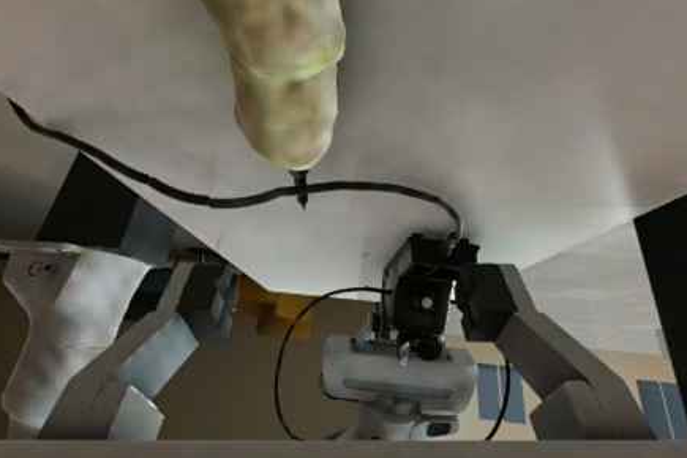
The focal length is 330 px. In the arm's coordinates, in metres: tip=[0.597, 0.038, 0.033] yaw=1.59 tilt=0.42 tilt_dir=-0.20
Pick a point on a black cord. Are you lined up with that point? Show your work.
Black cord: pixel (179, 195)
Going straight down, the gripper lands at: (365, 70)
Offset right in the image ≈ -0.087 m
Offset up in the image ≈ -0.043 m
Image right, in the arm's axes = (cos(yaw), sin(yaw)) = (cos(1.59), sin(1.59)) = (-0.019, 1.000)
Image up, in the arm's axes = (-sin(yaw), cos(yaw)) = (-1.000, -0.019)
Move = offset right * image right + offset up * image up = -0.087 * (-0.019, 1.000) + (-0.043) * (-1.000, -0.019) = (0.045, -0.086) m
Goal = tip + move = (0.597, 0.038) + (0.045, -0.086) = (0.642, -0.048) m
Distance to move = sqrt(0.045^2 + (-0.086)^2) = 0.097 m
Lined up (within 0.02 m)? 0.097 >= 0.02, so no
